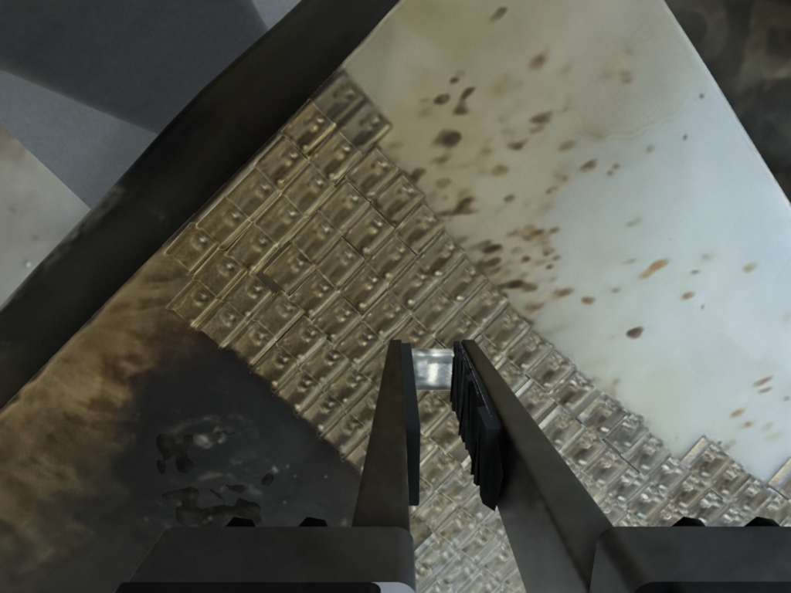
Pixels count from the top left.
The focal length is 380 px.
> Does the connector located at (728, 482) appear on the right-hand side relative to the gripper? Return a boolean.
True
> Measure how far the connector located at (728, 482) sits above or below the gripper's centerline in the wrist view. Reply in plain English.
The connector located at (728, 482) is 2.7in down.
> How far away along the pointing direction is the connector located at (728, 482) from the gripper fingertips? Reply in plain English.
1.3in more.
